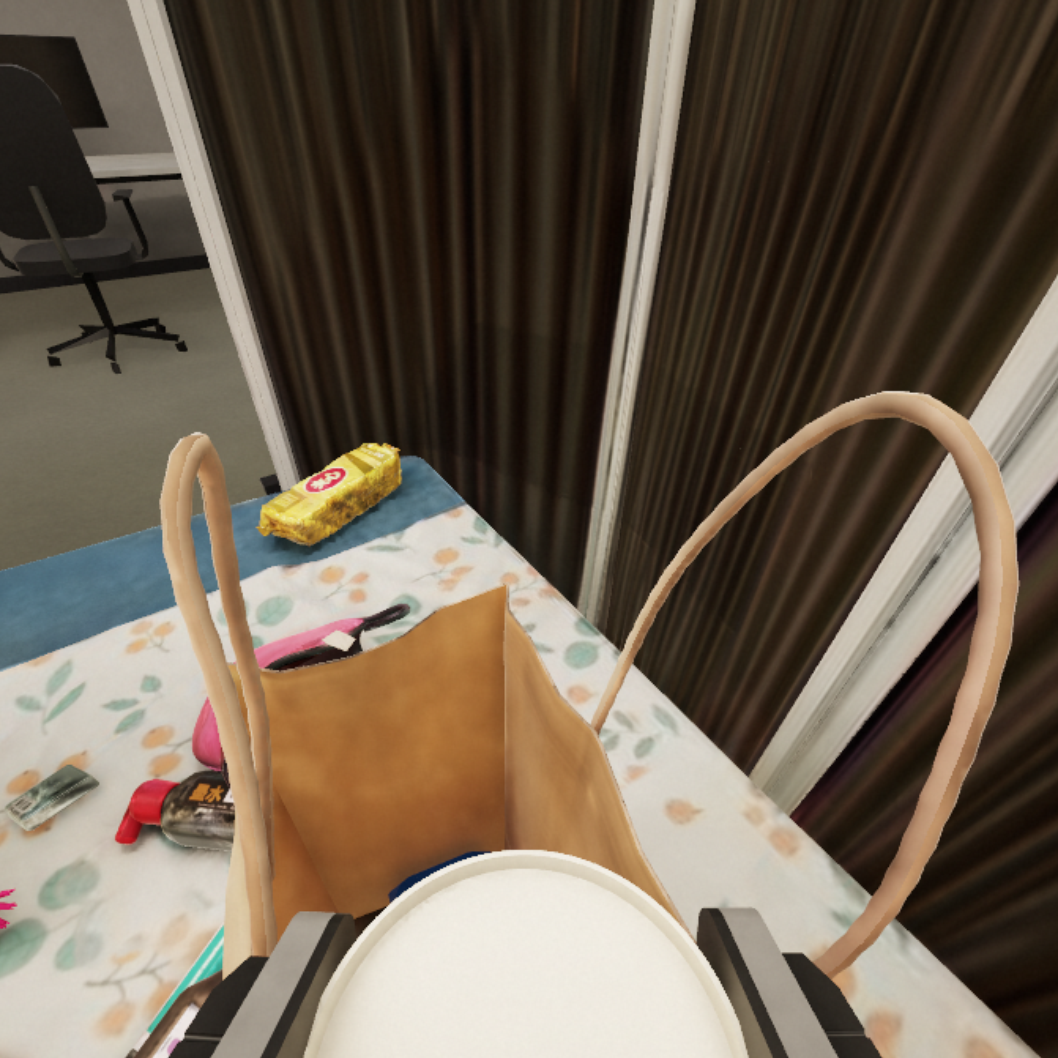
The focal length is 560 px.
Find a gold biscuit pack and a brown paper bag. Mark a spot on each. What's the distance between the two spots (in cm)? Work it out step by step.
Gold biscuit pack: pixel (312, 505), depth ≈ 60.6 cm
Brown paper bag: pixel (465, 710), depth ≈ 25.2 cm
Gap in the image plane ≈ 25.4 cm
Depth gap = 60.6 - 25.2 = 35.4 cm
Straight-line distance = sqrt(gap in the image plane^2 + depth gap^2) = sqrt(25.4^2 + 35.4^2) = 43.6 cm
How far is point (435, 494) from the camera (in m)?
0.71
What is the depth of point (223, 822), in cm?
36.5
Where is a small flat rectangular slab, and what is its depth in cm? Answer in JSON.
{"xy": [35, 811], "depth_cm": 38.7}
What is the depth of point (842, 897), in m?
0.36
